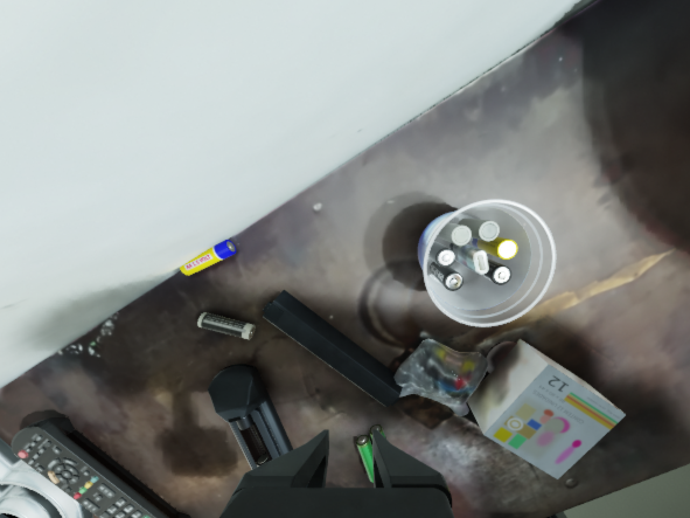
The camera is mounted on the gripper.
Query: State the distance between the gripper fingertips and the white printed box at [510, 394]. Round it.
Result: 0.15 m
Query: State the distance between the gripper fingertips and the black battery cover at [334, 343]. Round it.
Result: 0.10 m
Query: State the distance between the gripper fingertips and point [688, 270]. Round it.
Result: 0.32 m
Query: State the distance between the gripper fingertips and point [657, 325]. Round it.
Result: 0.30 m
